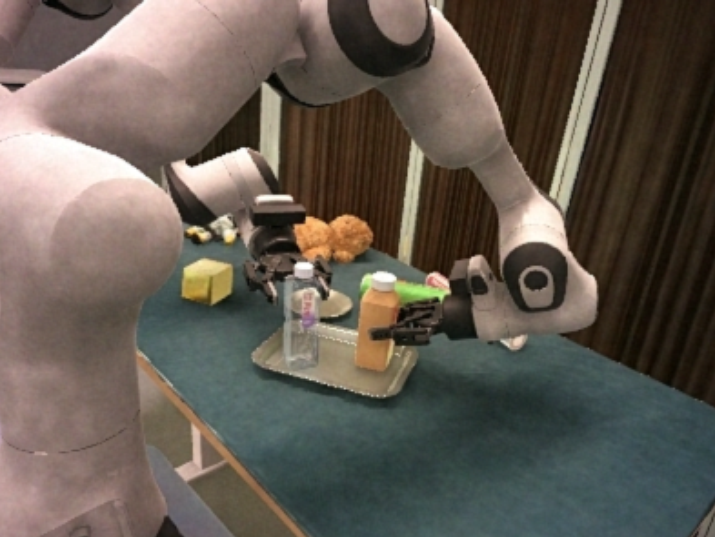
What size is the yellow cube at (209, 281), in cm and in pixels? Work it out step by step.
Actual size ≈ 8.8 cm
Edge pixels: (184, 277), (230, 285)
Apparent size = sqrt((230 - 184)^2 + (285 - 277)^2) = 47 px
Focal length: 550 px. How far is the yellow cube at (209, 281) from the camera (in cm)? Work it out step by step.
Distance from the camera = focal length * actual size / apparent size = 550 * 8.8 / 47 = 103.0 cm
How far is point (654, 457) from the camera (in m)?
0.779
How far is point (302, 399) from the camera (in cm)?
81.2
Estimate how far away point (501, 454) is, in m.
0.749
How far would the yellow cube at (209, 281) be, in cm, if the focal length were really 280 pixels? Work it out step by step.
Distance from the camera = focal length * actual size / apparent size = 280 * 8.8 / 47 = 52.4 cm
